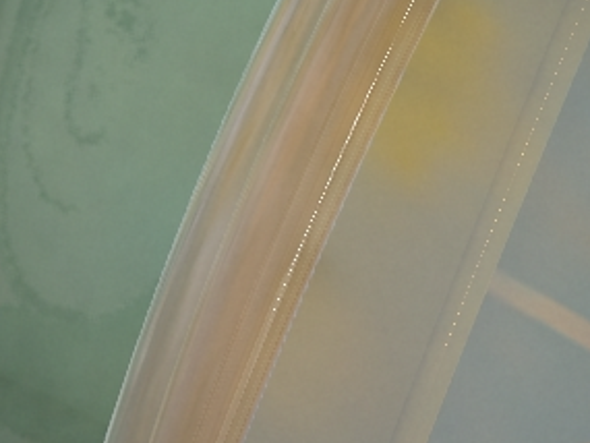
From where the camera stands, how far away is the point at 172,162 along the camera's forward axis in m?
0.324

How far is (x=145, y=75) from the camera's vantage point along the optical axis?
0.326m

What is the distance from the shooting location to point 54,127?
0.334 m

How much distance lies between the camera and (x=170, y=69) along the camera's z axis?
1.061ft

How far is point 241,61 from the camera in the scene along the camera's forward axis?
12.50 inches

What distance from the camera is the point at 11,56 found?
338mm

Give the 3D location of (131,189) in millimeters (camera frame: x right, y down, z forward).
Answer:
(-36, -7, 327)

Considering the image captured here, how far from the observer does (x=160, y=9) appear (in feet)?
1.063

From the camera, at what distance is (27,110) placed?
33.7 cm

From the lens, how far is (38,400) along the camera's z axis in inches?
13.36
